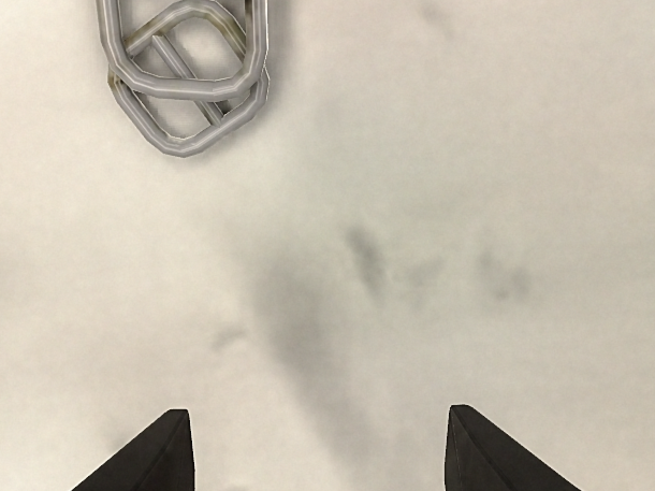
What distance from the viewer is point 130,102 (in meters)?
0.114

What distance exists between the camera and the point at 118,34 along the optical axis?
10.8 centimetres

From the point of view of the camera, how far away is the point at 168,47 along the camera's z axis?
0.110 m

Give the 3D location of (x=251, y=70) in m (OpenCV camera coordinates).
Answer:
(-0.011, -0.025, 0.107)

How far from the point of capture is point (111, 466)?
8.7 cm

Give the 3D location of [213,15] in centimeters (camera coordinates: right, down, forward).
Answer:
(-1.6, -3.2, 10.7)

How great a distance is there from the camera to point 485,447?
0.302 feet

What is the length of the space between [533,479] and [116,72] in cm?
7.8

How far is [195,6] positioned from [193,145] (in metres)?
0.021

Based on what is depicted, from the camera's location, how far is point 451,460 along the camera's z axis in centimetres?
11.0

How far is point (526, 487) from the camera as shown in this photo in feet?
0.262

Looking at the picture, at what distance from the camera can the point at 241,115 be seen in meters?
0.114
